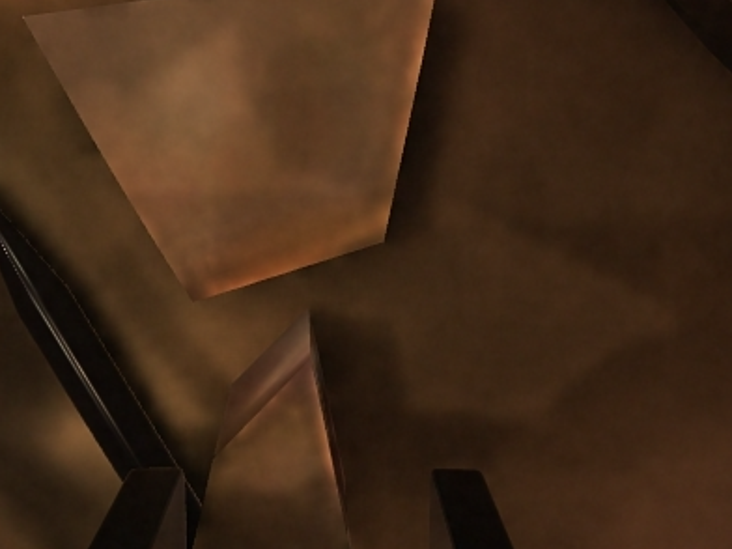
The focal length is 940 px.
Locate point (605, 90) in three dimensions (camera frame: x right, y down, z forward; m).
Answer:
(0.038, -0.029, 0.149)

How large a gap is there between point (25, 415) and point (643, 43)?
116 millimetres

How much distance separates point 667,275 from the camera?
0.155 meters

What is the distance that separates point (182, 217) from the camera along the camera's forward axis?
0.414 ft

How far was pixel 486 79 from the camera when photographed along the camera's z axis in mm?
148

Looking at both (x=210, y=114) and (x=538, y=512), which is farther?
(x=538, y=512)

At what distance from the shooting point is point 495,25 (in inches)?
5.78

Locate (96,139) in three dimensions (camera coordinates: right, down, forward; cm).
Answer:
(-3.6, -1.8, 12.4)

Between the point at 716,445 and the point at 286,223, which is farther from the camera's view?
the point at 716,445

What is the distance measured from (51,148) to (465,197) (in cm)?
6.6

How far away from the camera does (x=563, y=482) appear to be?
0.161 meters

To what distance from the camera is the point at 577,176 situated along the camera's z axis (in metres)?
0.152

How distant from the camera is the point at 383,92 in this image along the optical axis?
0.405 ft

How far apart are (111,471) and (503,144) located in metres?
0.084

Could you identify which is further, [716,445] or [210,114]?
[716,445]

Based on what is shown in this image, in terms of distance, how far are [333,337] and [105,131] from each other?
5.1cm

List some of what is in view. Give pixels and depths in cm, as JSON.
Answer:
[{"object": "dark pen", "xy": [122, 413], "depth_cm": 14.6}]

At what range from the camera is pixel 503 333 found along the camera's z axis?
155mm
